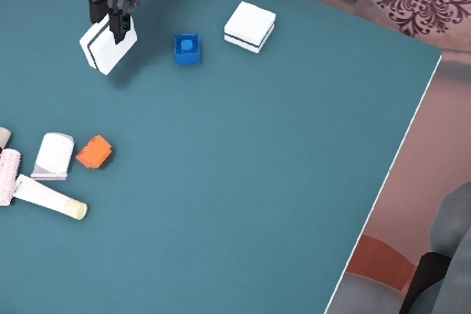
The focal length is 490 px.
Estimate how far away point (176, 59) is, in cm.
62.7
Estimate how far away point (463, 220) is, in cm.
34.7
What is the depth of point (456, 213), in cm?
35.5
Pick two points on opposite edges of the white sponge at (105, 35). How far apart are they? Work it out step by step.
Real size ≈ 4.9 cm
Edges: (93, 25), (125, 52)
Apparent size = √((125 - 93)² + (52 - 25)²) = 42 px
